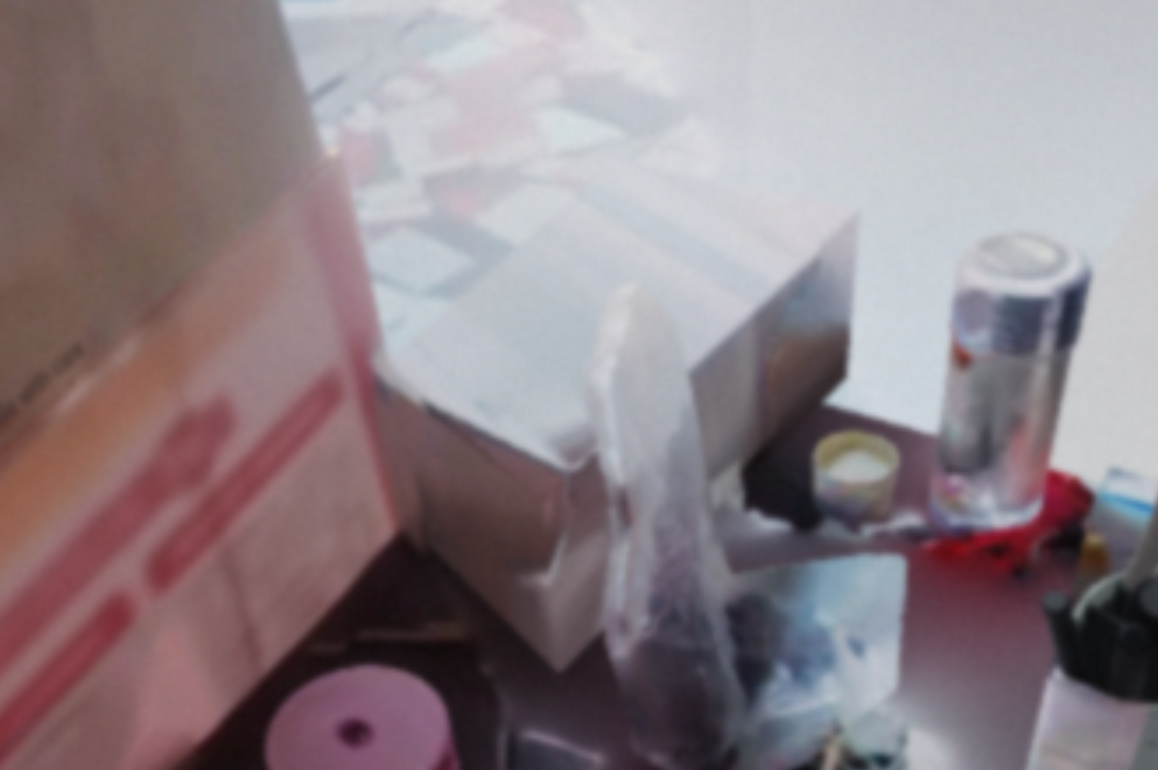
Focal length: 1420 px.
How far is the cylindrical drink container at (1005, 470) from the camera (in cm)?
85.2
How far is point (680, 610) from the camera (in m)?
0.806
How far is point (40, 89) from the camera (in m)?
0.642
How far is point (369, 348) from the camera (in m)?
0.885
